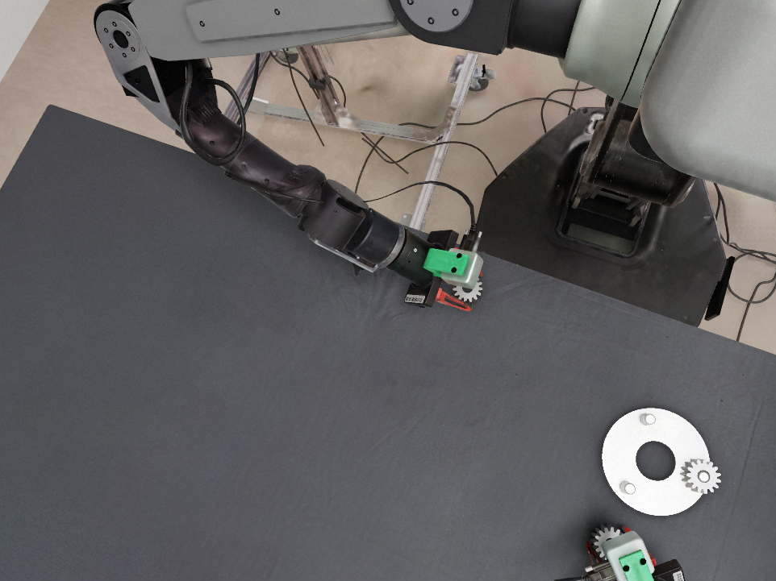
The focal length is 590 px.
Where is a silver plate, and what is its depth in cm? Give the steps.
Location: (617, 452)
Edges: (642, 512), (665, 410)
Apparent size = √((665 - 642)² + (512 - 410)²) = 105 px
Actual size ≈ 13.7 cm
Depth = focal length · actual size / apparent size = 590 · 13.7 / 105 = 77.0 cm
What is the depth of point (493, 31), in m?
0.449
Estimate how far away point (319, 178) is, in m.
0.689
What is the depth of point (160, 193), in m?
0.972
